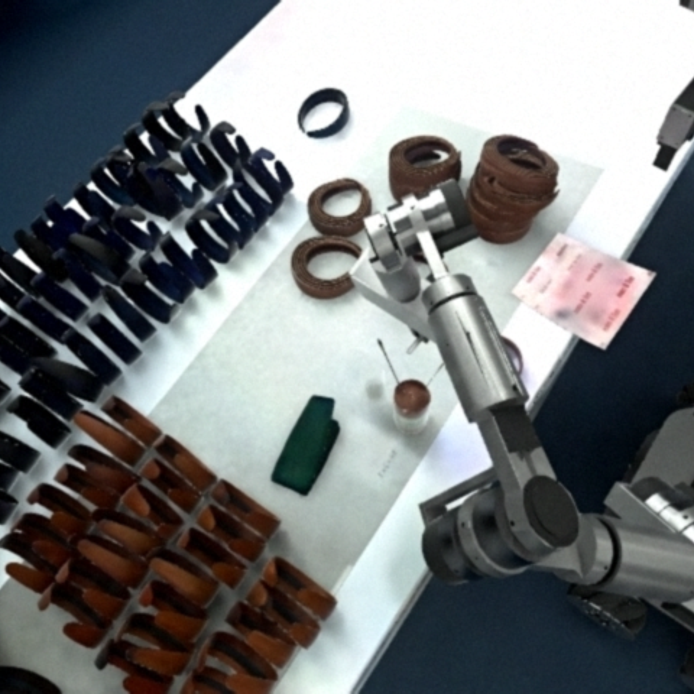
(1) Width of the dark green pouch please. Tell me briefly.
Solution: Just about 8 cm.
(2) Please, the length of the dark green pouch? Tell me briefly.
Solution: Approximately 18 cm.
(3) How wide is the pink flat square? Tell me briefly.
Solution: Somewhere near 21 cm.
(4) Estimate the distance that separates the dark green pouch near (x=294, y=469) and the brown coiled band near (x=328, y=230). Tell me briefly.
Solution: Straight line: 53 cm.
